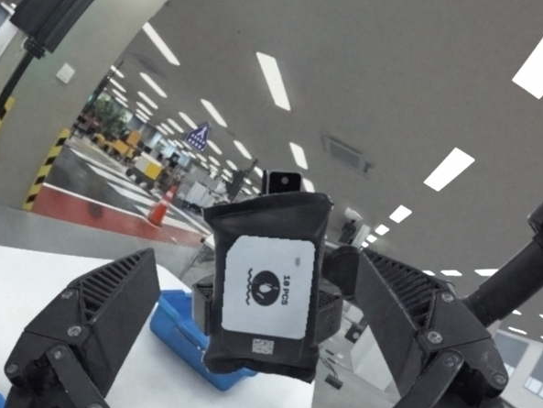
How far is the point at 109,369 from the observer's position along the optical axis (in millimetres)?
80

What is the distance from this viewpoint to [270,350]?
186 millimetres

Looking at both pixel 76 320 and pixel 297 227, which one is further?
pixel 297 227

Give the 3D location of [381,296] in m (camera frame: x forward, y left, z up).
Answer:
(0.105, -0.042, -0.035)

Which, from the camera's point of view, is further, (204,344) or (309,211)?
(204,344)

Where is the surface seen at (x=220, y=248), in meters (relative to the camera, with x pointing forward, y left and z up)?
(0.188, 0.033, -0.029)

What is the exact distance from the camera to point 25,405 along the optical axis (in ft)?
0.148

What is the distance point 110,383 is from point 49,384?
23 millimetres

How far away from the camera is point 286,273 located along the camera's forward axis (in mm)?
182

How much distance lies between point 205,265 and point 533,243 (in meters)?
1.864

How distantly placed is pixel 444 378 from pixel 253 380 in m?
0.607

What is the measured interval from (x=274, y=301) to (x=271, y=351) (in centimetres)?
3.9

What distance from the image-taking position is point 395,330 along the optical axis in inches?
3.56

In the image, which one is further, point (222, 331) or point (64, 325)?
point (222, 331)

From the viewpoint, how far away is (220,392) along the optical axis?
1.472 ft

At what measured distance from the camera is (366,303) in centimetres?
12.1

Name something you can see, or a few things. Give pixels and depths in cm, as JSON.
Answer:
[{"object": "black packet", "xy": [284, 251], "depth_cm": 18.3}]

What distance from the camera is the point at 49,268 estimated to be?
0.451 meters
